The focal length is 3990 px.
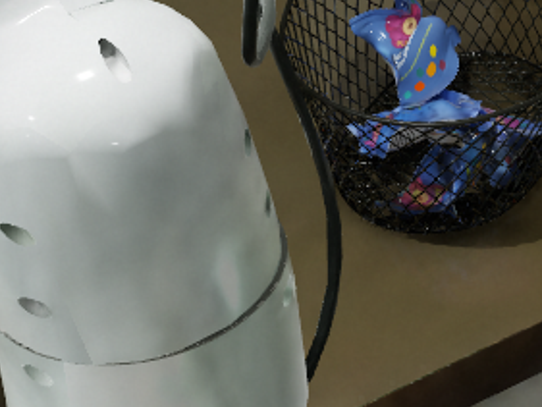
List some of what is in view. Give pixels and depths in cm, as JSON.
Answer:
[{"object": "crumpled blue wrapped snack", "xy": [431, 72], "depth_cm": 223.7}]

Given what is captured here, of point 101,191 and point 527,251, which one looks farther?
point 527,251

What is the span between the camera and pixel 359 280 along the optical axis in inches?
85.25

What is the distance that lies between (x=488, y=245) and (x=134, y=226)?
818 millimetres

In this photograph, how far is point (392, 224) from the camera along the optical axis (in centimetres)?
219.4

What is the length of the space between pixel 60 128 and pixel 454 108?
0.85 meters

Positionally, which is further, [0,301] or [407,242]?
[407,242]

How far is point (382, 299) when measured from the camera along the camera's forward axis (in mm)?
2153

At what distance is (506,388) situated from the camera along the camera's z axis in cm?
214.9

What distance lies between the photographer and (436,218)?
2.17 meters

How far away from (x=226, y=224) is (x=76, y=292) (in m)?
0.06

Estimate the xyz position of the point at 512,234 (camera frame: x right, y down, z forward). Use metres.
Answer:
(0.132, 0.017, 2.179)

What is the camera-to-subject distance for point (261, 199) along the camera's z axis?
4.651 feet

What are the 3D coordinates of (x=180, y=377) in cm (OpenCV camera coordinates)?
(-3.2, 6.1, 141.1)

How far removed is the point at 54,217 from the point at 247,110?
90.2 cm

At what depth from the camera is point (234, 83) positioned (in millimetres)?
2289

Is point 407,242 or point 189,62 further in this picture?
point 407,242

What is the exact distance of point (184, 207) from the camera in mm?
1379
